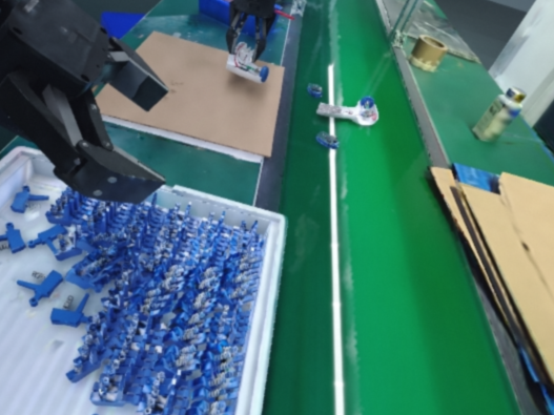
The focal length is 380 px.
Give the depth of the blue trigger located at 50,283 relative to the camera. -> 36.4 cm.
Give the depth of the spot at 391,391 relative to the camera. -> 43.3 cm.
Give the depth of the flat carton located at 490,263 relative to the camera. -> 60.6 cm.
